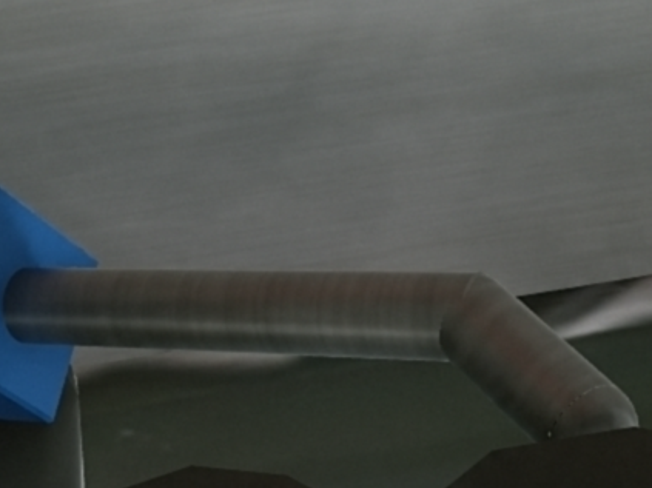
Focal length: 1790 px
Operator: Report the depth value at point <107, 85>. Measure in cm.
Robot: 38.1 centimeters.
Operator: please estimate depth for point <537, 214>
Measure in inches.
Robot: 17.8 inches.
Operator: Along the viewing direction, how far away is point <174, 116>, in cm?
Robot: 39.4 centimeters.
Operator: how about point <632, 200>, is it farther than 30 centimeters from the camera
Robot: Yes.
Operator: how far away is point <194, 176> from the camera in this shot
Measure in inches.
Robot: 16.2 inches.
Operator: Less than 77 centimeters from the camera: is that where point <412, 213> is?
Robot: Yes.
